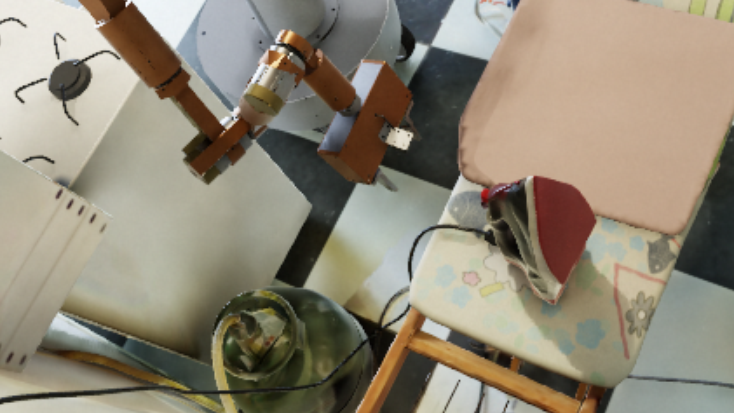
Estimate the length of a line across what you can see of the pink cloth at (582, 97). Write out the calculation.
Real size ≈ 36.9 cm
Edges: (485, 71), (724, 135)
Apparent size = √((724 − 485)² + (135 − 71)²) = 247 px
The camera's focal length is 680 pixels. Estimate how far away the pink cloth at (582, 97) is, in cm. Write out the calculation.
Distance from the camera = focal length × real size / apparent size = 680 × 36.9 / 247 = 101.6 cm
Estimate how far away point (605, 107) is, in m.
1.03
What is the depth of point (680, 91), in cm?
100.9
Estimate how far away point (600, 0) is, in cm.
109.6
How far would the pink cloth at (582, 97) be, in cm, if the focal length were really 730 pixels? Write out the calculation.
Distance from the camera = focal length × real size / apparent size = 730 × 36.9 / 247 = 109.1 cm
